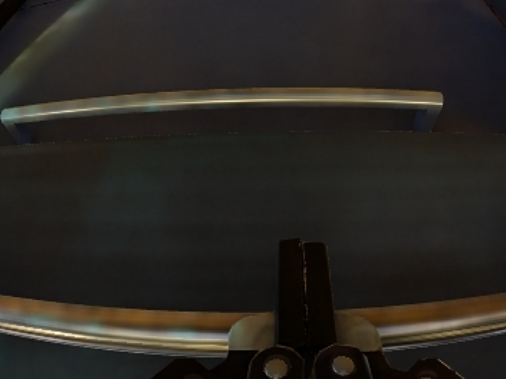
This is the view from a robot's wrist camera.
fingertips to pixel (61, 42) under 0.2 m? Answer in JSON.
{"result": false}

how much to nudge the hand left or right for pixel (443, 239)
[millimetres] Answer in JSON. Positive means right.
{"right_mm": 72}

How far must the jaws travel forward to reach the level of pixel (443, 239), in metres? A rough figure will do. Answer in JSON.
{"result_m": 0.04}

